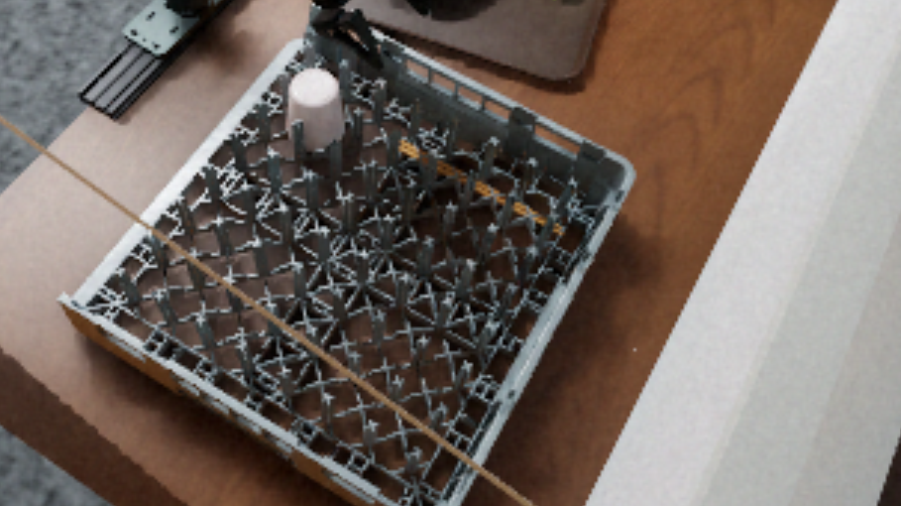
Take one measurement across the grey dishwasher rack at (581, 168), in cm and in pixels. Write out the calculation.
Real size ≈ 50.5 cm
Edge pixels: (246, 89), (561, 318)
Apparent size = sqrt((561 - 246)^2 + (318 - 89)^2) = 389 px
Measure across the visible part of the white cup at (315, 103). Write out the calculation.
Real size ≈ 10.3 cm
Edge pixels: (315, 68), (315, 151)
Apparent size = 151 - 68 = 83 px
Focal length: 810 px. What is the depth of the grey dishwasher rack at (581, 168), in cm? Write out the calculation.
Depth = focal length * real size / apparent size = 810 * 50.5 / 389 = 105.2 cm
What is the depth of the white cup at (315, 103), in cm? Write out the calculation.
Depth = focal length * real size / apparent size = 810 * 10.3 / 83 = 100.5 cm
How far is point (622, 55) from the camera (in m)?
1.160
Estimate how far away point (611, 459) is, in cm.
89.3
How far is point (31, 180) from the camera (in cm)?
101.5
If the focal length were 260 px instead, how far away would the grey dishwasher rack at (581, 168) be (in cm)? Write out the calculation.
Depth = focal length * real size / apparent size = 260 * 50.5 / 389 = 33.8 cm
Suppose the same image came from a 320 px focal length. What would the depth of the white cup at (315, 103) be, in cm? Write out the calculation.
Depth = focal length * real size / apparent size = 320 * 10.3 / 83 = 39.7 cm
